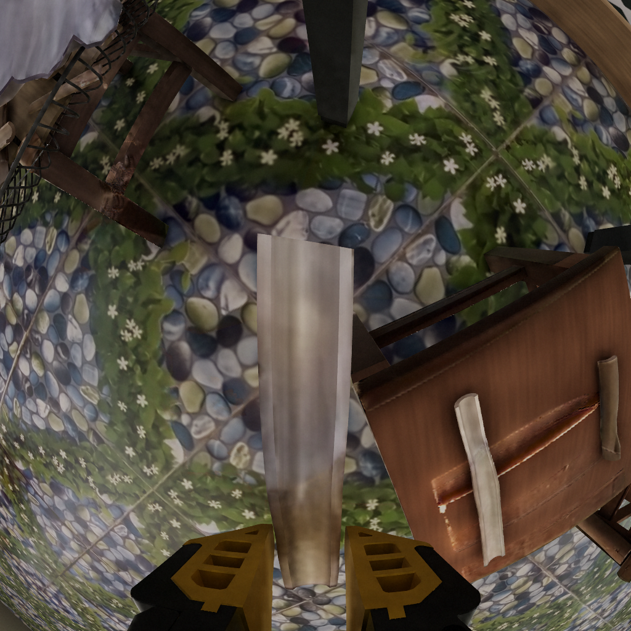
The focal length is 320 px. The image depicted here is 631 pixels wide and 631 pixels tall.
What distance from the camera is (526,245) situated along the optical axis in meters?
0.40

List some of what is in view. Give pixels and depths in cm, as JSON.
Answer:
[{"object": "thin stick", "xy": [607, 394], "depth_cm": 16.4}, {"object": "long pale strip", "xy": [304, 435], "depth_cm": 8.8}, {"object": "round wire basket", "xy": [3, 188], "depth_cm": 10.5}]

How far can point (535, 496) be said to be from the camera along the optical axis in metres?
0.19

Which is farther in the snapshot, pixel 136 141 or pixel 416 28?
pixel 416 28

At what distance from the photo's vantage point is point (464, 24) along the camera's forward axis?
1.165ft

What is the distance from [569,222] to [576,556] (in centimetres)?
80.1

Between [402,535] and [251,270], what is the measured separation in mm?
513

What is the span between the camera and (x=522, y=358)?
0.569 feet

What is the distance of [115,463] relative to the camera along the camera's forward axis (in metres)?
0.49

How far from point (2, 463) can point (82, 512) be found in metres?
0.34

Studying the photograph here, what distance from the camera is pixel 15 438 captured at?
0.52 meters

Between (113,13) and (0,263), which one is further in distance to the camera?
(0,263)

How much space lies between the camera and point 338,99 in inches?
12.62

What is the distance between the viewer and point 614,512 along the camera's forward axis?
0.826ft

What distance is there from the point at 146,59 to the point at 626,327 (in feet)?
2.48

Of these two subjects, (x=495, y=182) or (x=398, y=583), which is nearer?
(x=398, y=583)

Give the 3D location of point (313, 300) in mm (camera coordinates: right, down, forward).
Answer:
(0, -4, 79)

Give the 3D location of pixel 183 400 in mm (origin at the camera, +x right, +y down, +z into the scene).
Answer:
(-203, 132, 460)
